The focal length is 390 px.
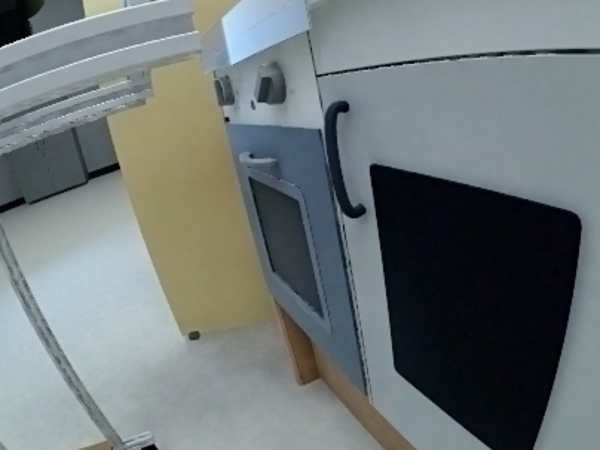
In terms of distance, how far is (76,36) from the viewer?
9.4 centimetres

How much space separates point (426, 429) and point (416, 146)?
0.887 ft

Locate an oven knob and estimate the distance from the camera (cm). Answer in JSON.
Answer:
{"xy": [268, 77], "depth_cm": 34.8}

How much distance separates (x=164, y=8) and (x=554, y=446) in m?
0.292

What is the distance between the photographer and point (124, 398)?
84.4 cm

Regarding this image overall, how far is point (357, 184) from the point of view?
29.8 cm

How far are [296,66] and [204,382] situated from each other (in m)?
0.792

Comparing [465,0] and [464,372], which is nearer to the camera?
[465,0]

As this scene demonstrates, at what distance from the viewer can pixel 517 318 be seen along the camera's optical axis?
181 millimetres

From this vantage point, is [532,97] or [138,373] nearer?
[532,97]

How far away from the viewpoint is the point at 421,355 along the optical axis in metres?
0.287

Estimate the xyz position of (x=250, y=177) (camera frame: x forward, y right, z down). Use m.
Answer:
(0.571, -0.074, -0.071)

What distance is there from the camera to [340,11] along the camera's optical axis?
23.4 cm

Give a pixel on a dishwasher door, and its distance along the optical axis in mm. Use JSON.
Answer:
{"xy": [562, 253], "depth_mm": 144}

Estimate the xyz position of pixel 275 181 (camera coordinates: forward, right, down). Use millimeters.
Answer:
(461, -29, -51)

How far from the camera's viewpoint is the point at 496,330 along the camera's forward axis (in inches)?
7.81

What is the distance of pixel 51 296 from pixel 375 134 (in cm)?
176.1

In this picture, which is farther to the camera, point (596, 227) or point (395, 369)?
point (395, 369)

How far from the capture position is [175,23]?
0.111 meters

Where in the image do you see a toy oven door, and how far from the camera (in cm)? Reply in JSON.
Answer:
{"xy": [314, 242], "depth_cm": 41.4}
